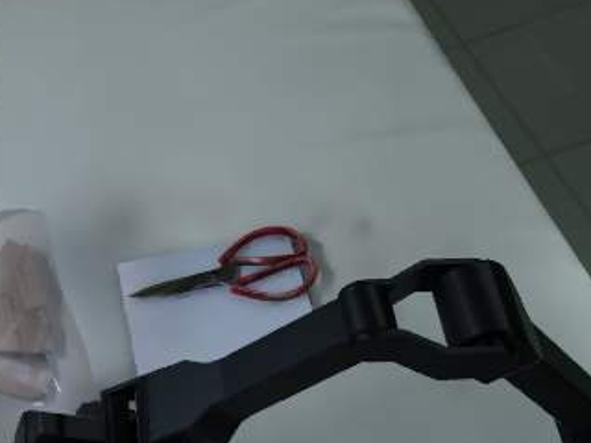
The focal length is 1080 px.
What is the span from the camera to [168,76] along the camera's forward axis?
1.42m

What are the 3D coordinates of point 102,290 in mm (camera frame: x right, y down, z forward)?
(-217, 78, 1202)

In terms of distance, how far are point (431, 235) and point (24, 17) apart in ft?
2.14

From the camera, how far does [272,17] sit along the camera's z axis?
1.50 meters

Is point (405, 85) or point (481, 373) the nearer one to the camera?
point (481, 373)

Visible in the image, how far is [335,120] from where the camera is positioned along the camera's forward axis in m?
1.37

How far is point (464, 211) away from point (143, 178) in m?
0.39

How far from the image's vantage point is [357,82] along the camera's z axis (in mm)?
1419

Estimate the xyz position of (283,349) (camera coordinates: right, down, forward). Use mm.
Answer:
(-9, 94, 788)

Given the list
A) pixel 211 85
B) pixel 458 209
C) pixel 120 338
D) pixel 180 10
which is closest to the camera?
pixel 120 338

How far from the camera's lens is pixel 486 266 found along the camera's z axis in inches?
31.18

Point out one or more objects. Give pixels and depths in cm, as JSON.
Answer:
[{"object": "red handled scissors", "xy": [294, 261], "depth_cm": 120.4}]

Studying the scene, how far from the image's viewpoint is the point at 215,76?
1422 mm

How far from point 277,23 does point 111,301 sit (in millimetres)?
502

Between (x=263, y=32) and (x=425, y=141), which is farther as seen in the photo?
(x=263, y=32)

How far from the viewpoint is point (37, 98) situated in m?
1.39

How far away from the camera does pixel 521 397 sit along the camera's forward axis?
1129 mm

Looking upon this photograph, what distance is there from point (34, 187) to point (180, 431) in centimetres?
57.9
